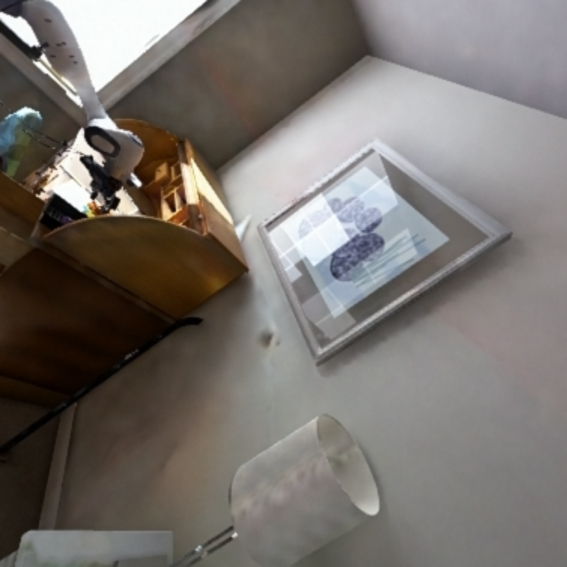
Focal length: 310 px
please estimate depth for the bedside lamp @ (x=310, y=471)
1.8 feet
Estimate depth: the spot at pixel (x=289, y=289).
4.2 feet
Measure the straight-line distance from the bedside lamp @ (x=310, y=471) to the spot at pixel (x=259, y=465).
0.5 feet
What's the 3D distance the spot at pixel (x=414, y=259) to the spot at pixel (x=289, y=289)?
1.7 feet
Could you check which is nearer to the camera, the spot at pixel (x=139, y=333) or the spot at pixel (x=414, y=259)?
the spot at pixel (x=414, y=259)
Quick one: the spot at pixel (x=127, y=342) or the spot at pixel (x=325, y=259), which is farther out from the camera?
the spot at pixel (x=127, y=342)
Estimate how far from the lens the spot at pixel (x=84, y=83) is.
4.7 feet
